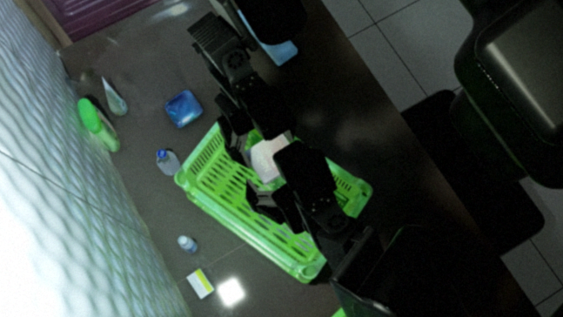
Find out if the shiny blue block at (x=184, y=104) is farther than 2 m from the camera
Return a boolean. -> false
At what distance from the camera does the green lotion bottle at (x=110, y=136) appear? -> 1.105 m, roughly.
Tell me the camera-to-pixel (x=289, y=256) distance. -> About 0.926 m from the camera.
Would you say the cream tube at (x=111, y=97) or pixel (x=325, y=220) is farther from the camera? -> It's the cream tube at (x=111, y=97).
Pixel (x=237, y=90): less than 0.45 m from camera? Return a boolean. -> false
